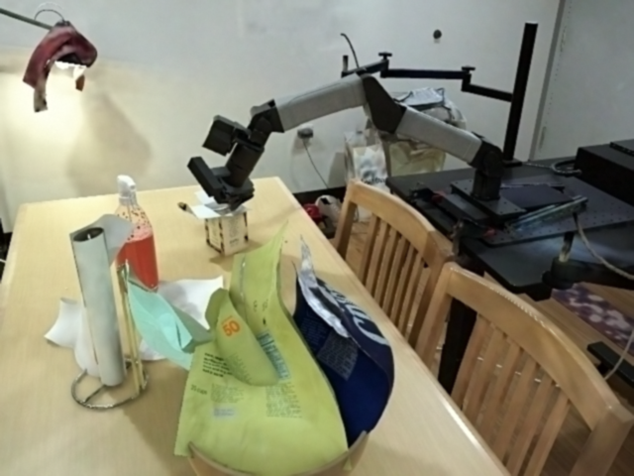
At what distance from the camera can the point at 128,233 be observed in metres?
1.006

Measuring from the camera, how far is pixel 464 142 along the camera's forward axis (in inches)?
49.87

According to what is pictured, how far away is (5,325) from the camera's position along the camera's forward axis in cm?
112.4

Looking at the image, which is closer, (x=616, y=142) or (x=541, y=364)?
(x=541, y=364)

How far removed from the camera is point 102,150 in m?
2.911

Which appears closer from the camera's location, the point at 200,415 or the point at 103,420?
the point at 200,415

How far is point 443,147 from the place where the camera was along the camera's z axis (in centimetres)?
126.8

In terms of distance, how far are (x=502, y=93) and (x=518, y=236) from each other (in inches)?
22.49

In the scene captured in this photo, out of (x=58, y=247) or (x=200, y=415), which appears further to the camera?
(x=58, y=247)

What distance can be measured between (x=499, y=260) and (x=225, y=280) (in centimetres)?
58.9

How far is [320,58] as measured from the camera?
3133 mm

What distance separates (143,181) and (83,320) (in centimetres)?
219.3

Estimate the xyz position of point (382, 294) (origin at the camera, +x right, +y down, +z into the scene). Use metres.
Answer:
(0.170, 0.144, 1.505)

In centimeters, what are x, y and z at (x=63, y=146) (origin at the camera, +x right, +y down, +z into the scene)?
(-123.0, -44.5, 283.3)

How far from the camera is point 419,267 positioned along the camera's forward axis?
1.331 meters

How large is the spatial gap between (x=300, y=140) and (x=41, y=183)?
136.7 cm

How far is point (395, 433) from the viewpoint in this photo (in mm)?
899
